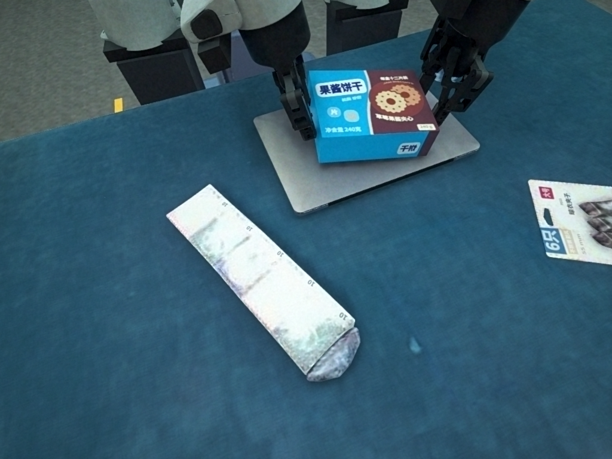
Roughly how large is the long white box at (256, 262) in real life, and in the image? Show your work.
True size ≈ 30.0 cm
Edge pixels: (196, 193), (347, 368)
Size in the image = √((347 - 196)² + (368 - 193)²) = 231 px
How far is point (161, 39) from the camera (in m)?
0.657
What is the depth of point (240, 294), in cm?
36.7
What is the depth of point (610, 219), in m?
0.403
